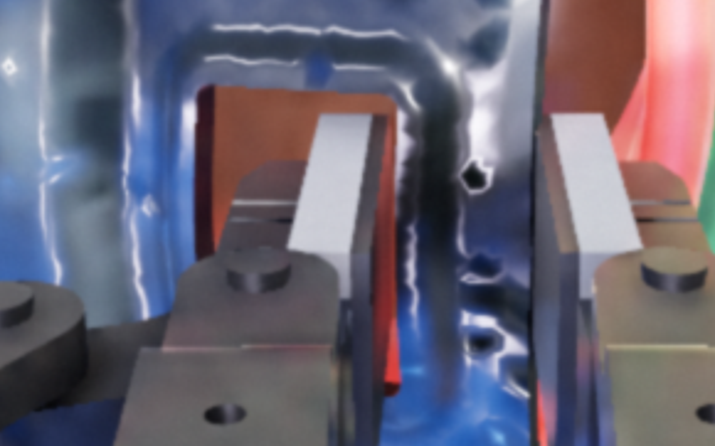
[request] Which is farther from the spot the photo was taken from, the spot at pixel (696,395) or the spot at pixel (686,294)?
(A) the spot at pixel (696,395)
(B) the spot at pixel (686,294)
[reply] B
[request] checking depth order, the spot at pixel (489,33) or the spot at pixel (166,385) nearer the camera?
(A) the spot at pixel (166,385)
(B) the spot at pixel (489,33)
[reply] A
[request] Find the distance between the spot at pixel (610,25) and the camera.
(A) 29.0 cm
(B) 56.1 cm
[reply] A
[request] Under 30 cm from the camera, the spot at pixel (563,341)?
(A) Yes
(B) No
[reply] A
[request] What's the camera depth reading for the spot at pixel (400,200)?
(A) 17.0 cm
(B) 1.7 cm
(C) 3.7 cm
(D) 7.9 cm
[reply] A
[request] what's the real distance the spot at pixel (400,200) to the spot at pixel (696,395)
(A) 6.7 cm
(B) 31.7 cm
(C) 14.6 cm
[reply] A
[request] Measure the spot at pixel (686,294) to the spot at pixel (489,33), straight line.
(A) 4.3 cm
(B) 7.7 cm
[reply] A
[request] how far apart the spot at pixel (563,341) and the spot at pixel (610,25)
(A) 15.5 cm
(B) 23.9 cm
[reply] A
